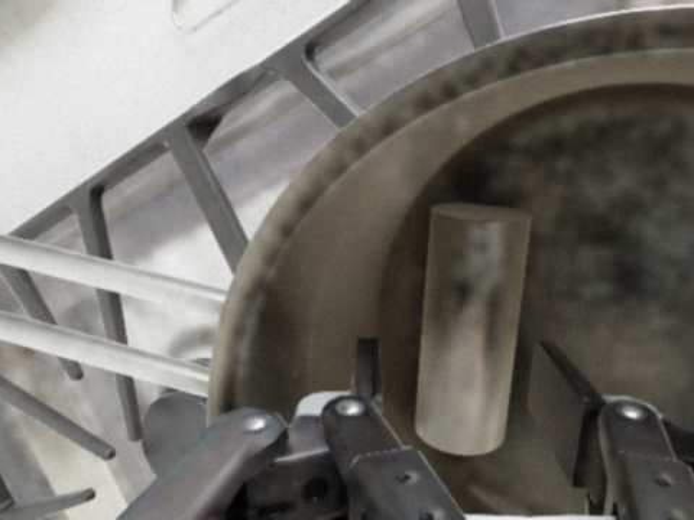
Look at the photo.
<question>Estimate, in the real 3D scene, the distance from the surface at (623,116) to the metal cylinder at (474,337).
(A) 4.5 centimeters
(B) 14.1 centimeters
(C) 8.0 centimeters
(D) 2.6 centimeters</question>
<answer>(C)</answer>
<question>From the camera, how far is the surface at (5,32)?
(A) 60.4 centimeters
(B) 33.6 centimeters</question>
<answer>(B)</answer>
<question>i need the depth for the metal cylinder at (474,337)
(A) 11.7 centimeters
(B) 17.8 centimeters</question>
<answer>(B)</answer>
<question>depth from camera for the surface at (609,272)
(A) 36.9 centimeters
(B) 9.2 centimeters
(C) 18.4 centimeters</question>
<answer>(C)</answer>
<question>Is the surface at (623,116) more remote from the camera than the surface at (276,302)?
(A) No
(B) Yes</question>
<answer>(B)</answer>
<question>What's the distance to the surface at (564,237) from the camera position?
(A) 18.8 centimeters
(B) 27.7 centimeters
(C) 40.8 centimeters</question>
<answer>(A)</answer>
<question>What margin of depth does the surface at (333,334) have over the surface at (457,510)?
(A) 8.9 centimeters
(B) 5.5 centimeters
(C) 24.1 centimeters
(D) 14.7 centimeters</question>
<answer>(A)</answer>
